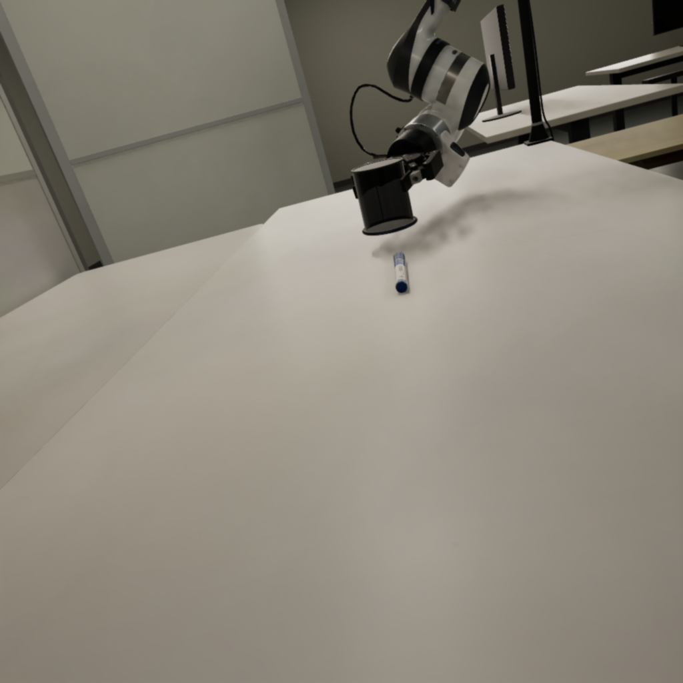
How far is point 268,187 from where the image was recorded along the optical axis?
215.4 centimetres

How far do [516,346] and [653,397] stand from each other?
13.4cm

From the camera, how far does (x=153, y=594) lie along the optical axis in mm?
330

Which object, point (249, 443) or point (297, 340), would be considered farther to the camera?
point (297, 340)

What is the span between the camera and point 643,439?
1.112 ft

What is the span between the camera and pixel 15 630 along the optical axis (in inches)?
13.14

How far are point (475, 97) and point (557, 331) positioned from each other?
24.36 inches

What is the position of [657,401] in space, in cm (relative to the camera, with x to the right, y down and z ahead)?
(20.8, 3.9, 36.9)

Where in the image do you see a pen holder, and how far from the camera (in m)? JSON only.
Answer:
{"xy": [378, 198], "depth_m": 0.857}

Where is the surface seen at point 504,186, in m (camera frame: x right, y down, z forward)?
(0.329, -0.313, 1.133)

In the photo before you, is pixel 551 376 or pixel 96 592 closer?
pixel 96 592

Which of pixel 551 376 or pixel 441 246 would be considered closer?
pixel 551 376

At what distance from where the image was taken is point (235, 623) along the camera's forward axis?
0.964 ft

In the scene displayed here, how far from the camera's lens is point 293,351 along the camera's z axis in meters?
0.623

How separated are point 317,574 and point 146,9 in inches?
79.47

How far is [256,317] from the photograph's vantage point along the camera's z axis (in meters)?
0.775

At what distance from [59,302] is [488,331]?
1106 millimetres

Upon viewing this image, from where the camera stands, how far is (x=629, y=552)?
10.61 inches
